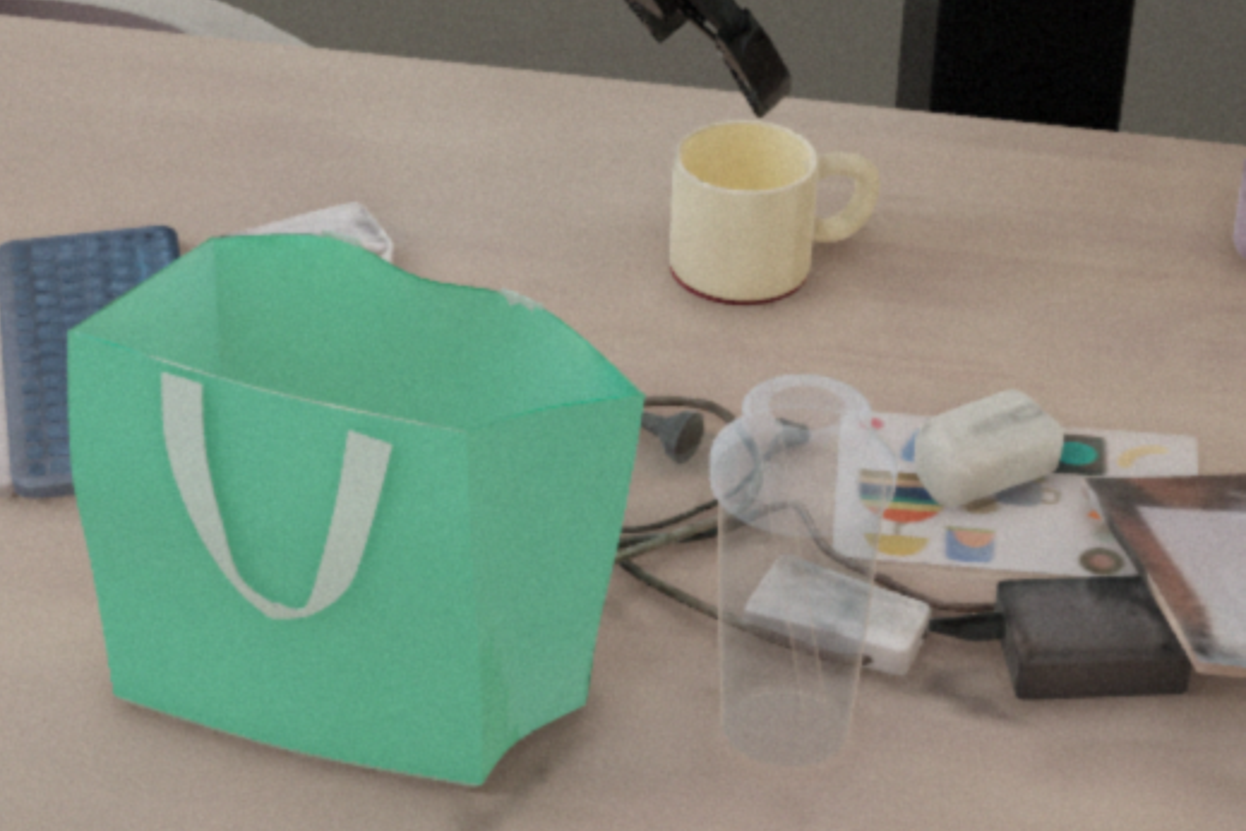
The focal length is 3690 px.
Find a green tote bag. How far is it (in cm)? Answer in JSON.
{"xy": [454, 531], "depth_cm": 187.8}
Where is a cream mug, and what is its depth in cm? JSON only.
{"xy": [762, 222], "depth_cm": 235.2}
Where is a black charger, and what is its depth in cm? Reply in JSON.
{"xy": [1105, 652], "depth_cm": 204.9}
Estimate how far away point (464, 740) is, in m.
1.977
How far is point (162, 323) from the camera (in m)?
1.970
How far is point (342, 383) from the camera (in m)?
2.027
